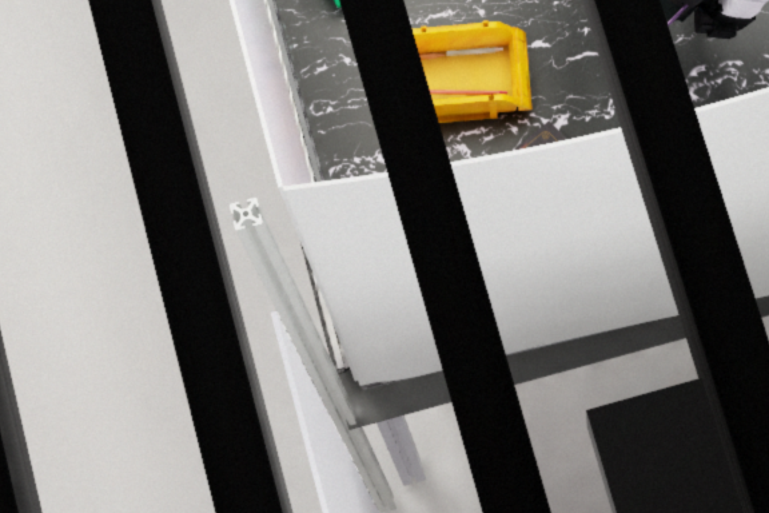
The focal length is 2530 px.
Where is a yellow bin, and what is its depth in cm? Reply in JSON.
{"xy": [446, 75], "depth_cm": 368.7}
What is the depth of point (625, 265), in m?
3.249
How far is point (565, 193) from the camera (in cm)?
284.0
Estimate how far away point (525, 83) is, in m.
3.639
